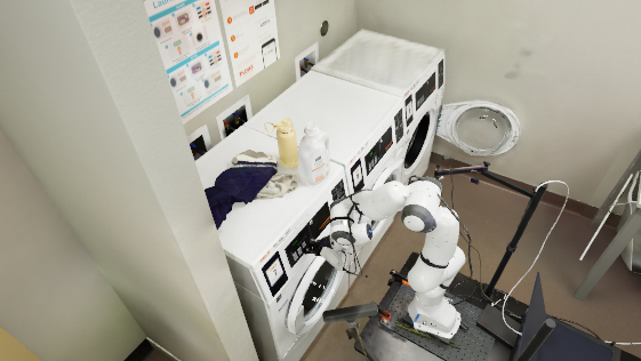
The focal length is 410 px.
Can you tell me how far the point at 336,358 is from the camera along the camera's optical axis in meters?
2.47

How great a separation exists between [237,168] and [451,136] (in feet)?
6.59

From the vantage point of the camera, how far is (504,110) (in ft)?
9.54

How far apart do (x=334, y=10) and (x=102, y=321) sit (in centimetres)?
238.7

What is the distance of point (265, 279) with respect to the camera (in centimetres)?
170.2

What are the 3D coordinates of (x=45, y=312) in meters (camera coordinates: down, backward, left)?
(0.574, -1.821, 1.196)

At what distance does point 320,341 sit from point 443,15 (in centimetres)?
230.9

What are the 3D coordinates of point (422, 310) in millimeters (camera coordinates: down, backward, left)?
(540, -1704, -424)

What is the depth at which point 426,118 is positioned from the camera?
3067 millimetres

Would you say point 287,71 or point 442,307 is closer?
point 442,307

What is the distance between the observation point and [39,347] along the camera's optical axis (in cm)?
186.1

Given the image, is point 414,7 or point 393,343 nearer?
point 393,343

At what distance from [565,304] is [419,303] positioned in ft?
5.16

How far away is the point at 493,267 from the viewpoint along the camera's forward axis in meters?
2.89

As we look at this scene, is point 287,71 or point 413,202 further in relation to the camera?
point 287,71

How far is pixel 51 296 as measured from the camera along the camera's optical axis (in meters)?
1.82

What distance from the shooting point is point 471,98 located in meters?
3.11
